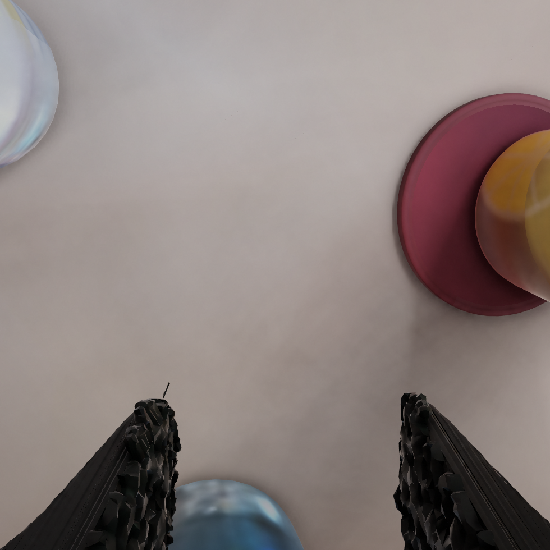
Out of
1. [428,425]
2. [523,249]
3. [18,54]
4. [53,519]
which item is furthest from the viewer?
[523,249]

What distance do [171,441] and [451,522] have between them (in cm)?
4.7

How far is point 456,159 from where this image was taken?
262 mm

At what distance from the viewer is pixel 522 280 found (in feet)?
0.792

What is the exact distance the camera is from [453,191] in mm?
265

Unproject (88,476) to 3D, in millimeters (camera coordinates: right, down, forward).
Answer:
(-22, 24, 82)

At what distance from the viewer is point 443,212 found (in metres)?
0.266

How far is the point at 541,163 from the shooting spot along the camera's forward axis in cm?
22.5

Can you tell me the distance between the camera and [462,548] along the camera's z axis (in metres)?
0.076

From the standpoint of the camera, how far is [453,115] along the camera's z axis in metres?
0.258

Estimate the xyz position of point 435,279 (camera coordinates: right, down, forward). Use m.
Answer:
(0.064, 0.002, 0.271)

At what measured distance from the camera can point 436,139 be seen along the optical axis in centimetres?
25.9

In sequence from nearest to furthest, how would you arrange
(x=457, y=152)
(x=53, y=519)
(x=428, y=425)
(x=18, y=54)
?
(x=53, y=519)
(x=428, y=425)
(x=18, y=54)
(x=457, y=152)

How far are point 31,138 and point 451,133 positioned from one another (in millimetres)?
152

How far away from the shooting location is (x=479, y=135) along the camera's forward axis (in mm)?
262

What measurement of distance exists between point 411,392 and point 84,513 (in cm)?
5.2

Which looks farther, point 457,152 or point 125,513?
point 457,152

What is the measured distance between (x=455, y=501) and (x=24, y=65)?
0.472 feet

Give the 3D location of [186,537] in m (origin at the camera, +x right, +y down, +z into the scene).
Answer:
(-0.031, 0.091, 0.235)

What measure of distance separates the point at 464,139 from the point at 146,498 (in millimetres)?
211

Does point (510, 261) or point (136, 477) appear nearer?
point (136, 477)

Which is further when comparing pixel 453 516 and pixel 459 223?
pixel 459 223

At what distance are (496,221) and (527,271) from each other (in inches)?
0.89
